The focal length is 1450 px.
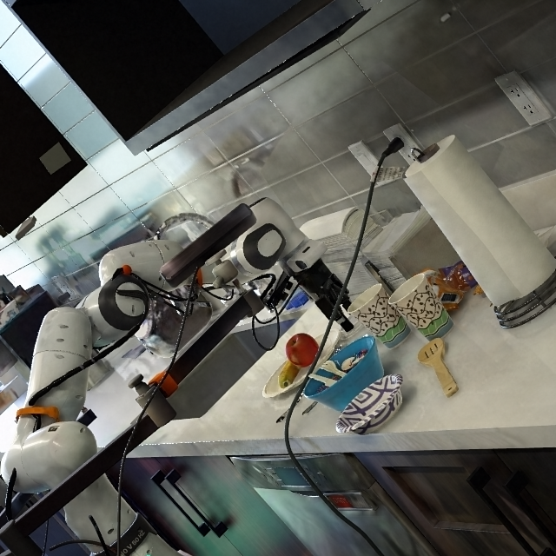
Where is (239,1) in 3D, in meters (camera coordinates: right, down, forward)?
(-0.082, -0.588, 3.091)

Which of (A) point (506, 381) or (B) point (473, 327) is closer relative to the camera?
(A) point (506, 381)

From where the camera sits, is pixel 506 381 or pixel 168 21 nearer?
pixel 506 381

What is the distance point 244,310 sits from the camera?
88.45 inches

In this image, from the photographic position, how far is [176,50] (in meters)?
3.26

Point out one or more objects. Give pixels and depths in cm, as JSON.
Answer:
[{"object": "patterned paper dish", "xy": [373, 399], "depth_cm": 267.2}, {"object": "folded paper towels", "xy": [327, 224], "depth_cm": 332.2}, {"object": "paper cup", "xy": [416, 308], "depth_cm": 271.6}, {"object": "paper towel roll", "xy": [488, 214], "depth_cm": 246.1}]

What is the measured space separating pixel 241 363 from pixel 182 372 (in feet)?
6.84

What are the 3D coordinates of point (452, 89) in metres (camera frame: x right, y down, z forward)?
(0.334, -0.363, 2.792)

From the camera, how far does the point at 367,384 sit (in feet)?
9.06

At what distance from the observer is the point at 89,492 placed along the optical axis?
8.803 feet

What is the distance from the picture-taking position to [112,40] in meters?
3.20

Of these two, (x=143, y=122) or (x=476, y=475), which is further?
(x=143, y=122)

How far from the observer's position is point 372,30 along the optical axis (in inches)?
111.99

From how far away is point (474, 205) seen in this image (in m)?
2.46

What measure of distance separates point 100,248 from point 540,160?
2.38 m

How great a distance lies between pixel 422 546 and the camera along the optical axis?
9.219 feet

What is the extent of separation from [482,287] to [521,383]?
0.30 meters

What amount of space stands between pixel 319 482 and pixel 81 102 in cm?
161.7
